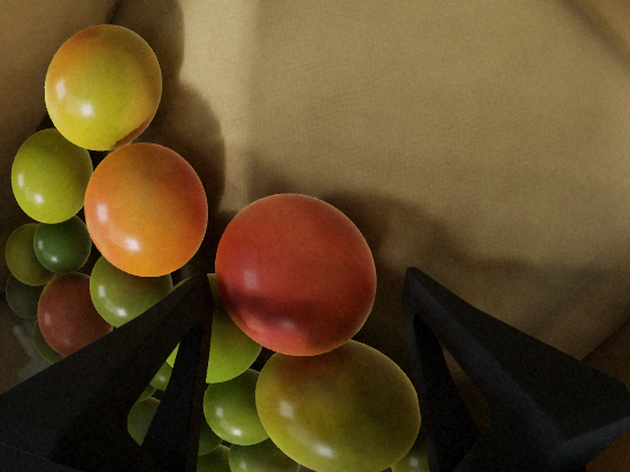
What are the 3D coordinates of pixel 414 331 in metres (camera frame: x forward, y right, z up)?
(0.103, 0.029, -0.028)

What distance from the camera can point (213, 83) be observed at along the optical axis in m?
0.129

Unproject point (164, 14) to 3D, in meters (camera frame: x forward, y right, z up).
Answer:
(0.125, -0.062, 0.091)

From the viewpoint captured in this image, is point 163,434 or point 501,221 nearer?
point 163,434

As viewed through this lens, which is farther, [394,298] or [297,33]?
[394,298]

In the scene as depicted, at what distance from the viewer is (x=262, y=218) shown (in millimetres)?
102

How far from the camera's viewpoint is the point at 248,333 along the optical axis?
0.106m

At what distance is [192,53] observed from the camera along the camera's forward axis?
128 millimetres

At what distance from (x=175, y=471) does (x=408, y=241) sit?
105 mm

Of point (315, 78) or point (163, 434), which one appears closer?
point (163, 434)

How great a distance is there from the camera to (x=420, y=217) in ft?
0.408

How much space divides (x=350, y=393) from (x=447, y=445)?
3.5 cm

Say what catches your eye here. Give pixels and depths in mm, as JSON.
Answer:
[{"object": "yellow-green tomato", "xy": [85, 102], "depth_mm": 100}, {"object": "yellow green tomato", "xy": [344, 430], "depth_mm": 103}, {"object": "orange tomato", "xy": [145, 233], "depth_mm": 110}]

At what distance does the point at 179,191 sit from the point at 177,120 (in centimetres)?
4.1

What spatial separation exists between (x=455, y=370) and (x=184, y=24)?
0.179 meters

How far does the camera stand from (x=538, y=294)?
4.73 inches

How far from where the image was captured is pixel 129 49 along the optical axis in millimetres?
103

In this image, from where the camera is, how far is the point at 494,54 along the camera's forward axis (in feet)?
0.326
